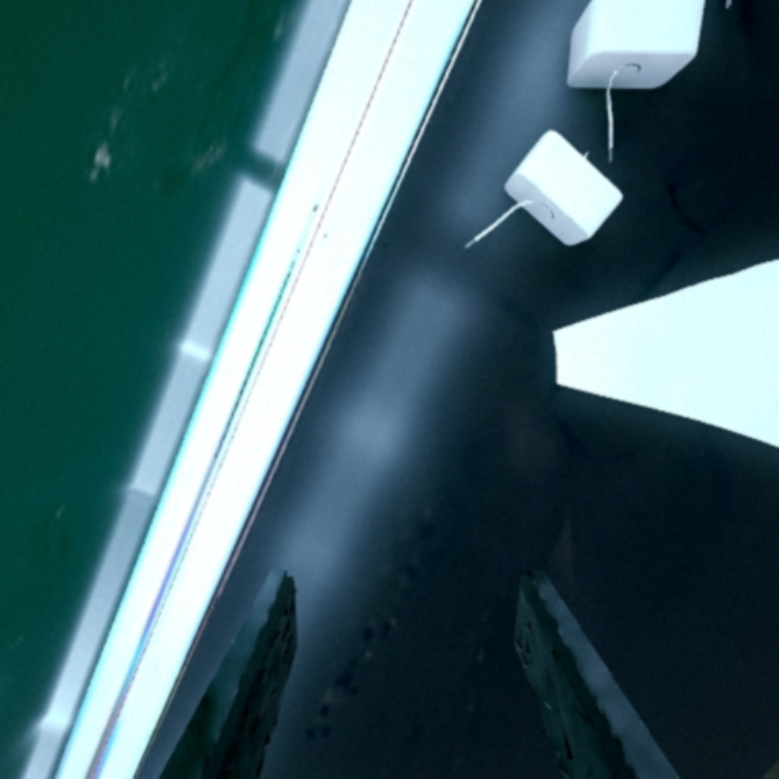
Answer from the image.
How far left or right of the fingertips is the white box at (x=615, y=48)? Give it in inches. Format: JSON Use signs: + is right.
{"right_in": 2.9}
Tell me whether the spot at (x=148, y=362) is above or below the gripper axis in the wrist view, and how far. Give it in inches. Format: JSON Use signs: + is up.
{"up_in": 2.2}
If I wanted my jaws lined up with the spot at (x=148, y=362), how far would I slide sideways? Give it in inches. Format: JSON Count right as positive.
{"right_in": -4.6}
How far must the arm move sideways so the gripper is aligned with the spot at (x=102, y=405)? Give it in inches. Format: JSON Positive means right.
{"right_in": -5.6}
